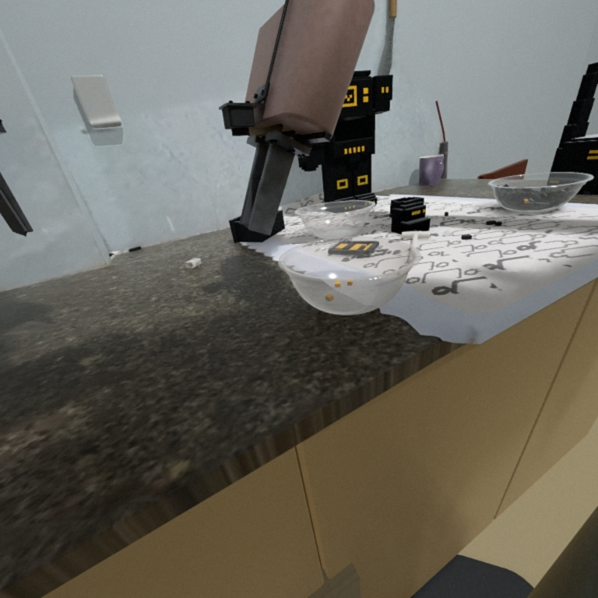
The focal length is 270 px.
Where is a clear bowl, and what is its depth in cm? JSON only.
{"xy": [307, 267], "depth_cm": 35.3}
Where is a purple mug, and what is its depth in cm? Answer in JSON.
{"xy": [428, 167], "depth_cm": 92.2}
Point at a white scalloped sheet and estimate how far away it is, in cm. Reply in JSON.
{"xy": [424, 307], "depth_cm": 28.7}
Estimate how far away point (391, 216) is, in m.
0.521
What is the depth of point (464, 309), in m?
0.274
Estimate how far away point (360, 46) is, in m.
0.216
